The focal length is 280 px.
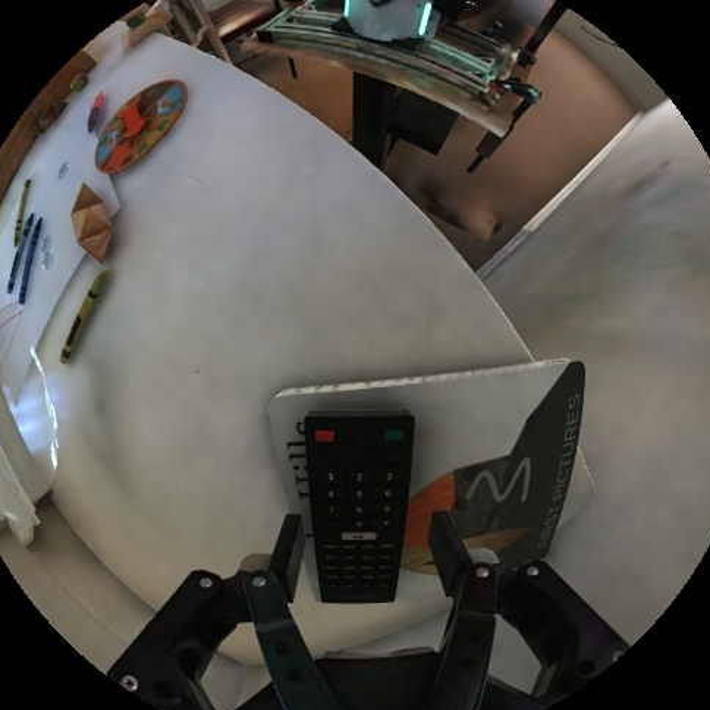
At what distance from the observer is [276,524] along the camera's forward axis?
153mm

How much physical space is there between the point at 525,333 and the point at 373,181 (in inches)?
19.06

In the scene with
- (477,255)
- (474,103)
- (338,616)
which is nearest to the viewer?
(338,616)

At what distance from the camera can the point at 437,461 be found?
13.2cm

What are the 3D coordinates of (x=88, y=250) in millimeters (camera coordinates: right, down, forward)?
(-176, -69, 116)

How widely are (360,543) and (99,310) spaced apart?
220mm

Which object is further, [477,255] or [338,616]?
[477,255]

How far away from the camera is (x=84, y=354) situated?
5.48 inches

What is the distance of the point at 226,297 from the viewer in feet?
0.45

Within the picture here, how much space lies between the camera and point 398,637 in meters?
0.16

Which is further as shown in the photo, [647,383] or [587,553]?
[647,383]

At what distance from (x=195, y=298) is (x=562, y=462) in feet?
0.79

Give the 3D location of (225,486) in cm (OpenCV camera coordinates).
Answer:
(-8.1, 8.3, 15.0)

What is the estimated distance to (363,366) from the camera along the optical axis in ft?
0.47

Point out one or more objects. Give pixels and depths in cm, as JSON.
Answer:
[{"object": "round game spinner", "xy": [135, 135], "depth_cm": 11.7}, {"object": "black remote control", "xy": [363, 462], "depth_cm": 11.1}]

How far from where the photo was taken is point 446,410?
0.13m

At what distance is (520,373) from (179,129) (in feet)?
0.87

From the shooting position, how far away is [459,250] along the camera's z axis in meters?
1.18
